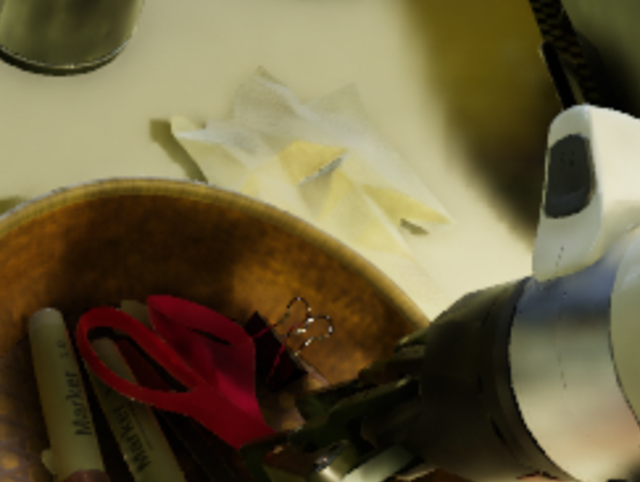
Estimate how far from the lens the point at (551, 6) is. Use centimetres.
The range from the camera to the point at (551, 6) is 121.8 cm.
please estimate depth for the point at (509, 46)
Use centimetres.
The point at (509, 46) sits 118.9 cm from the camera.
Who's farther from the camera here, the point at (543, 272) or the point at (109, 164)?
Checking the point at (543, 272) against the point at (109, 164), the farther from the camera turns out to be the point at (109, 164).
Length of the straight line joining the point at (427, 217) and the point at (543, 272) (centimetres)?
Taking depth into account, the point at (427, 217) and the point at (543, 272) are 33.5 cm apart.
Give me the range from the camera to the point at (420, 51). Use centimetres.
The point at (420, 51) is at a depth of 116.9 cm.
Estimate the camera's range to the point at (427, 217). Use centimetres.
The camera sees the point at (427, 217) at a depth of 107.6 cm.
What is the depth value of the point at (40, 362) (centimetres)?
The image puts the point at (40, 362) at a depth of 94.1 cm.
